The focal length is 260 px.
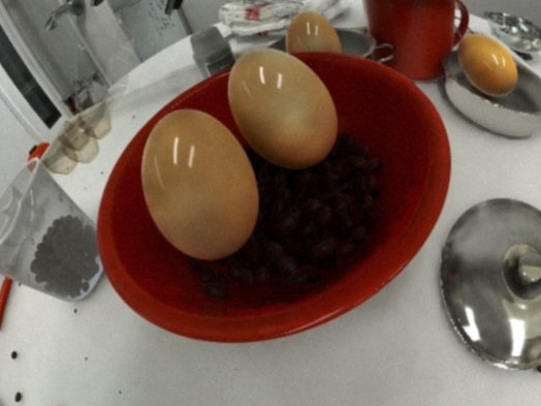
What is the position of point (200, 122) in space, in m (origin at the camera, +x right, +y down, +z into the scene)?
(-0.024, -0.027, 0.085)

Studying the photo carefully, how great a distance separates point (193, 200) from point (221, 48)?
0.199 meters

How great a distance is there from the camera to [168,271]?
0.370 ft

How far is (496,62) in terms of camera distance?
0.393ft

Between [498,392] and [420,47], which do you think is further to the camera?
[420,47]

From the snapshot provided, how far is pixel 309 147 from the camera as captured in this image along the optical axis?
0.355 ft

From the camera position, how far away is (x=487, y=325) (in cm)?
7.6

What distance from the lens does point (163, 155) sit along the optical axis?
0.262 ft

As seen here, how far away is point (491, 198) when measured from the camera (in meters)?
0.112

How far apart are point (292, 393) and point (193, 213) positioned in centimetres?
8.6

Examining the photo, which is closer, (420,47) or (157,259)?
(157,259)

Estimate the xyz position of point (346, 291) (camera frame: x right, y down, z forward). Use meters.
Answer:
(0.019, 0.022, 0.060)

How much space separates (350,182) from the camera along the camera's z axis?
0.466 feet

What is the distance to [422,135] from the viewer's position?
0.292 ft

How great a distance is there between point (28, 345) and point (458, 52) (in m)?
0.455

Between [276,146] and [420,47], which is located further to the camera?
[420,47]

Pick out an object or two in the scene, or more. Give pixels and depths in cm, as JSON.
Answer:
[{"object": "clear jug", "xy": [49, 239], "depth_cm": 11.7}, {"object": "egg", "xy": [300, 121], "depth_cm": 10.0}]
